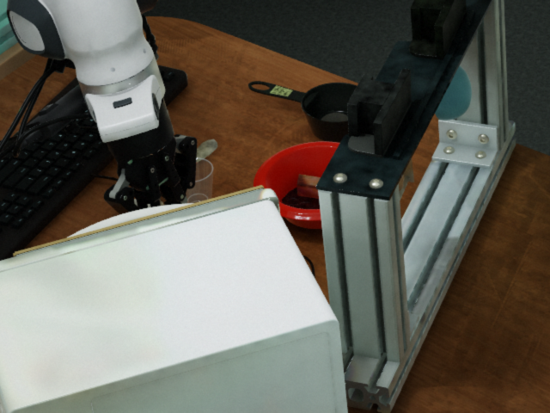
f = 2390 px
In this picture, how far from the camera is the spot at pixel (193, 102), in metres? Leave out the unit.
3.04
What's the distance between the spot at pixel (502, 244) and the spot at pixel (193, 102), in metres? Leave out the unit.
0.49
Find the depth of the spot at pixel (194, 245). Answer in metres. Leave out the unit.
2.49
